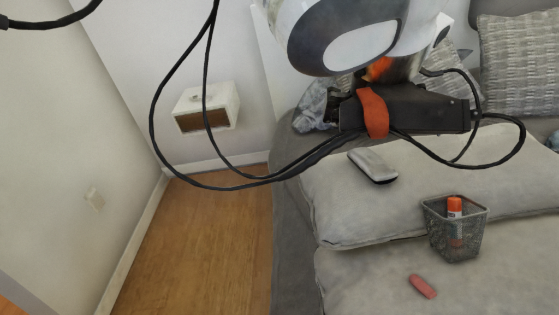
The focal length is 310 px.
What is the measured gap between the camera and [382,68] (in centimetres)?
33.9

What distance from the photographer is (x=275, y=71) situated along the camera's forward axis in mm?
1732

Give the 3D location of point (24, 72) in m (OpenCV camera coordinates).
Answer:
(-1.026, -0.341, 1.229)

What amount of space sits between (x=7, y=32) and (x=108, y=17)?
19.75 inches

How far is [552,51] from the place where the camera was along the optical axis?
1.192m

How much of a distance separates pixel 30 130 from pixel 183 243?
2.985ft

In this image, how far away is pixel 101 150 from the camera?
1.607 meters

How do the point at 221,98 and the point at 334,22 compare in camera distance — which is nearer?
the point at 334,22

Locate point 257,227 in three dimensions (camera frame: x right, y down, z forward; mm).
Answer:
(-122, 394, 1729)

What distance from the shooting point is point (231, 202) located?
6.333ft

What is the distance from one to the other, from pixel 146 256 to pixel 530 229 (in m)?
1.713

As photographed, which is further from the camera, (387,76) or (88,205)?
(88,205)

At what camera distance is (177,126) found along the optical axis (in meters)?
1.639

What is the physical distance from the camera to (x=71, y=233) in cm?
133.1

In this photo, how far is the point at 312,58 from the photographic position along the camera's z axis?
26.2 cm

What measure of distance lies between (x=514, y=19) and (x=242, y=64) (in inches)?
49.83

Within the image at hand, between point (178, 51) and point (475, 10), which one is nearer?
point (475, 10)
